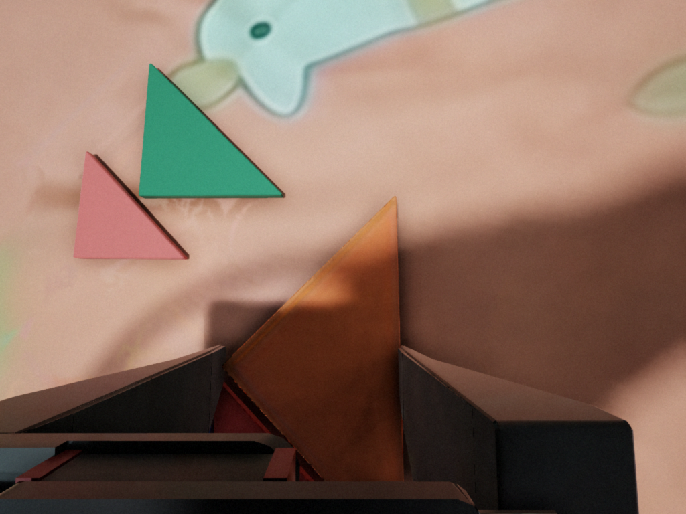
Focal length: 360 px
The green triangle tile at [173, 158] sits 15 centimeters from the camera.
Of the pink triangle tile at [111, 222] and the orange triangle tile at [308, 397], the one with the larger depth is the pink triangle tile.
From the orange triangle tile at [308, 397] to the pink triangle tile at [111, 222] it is 10 centimeters.
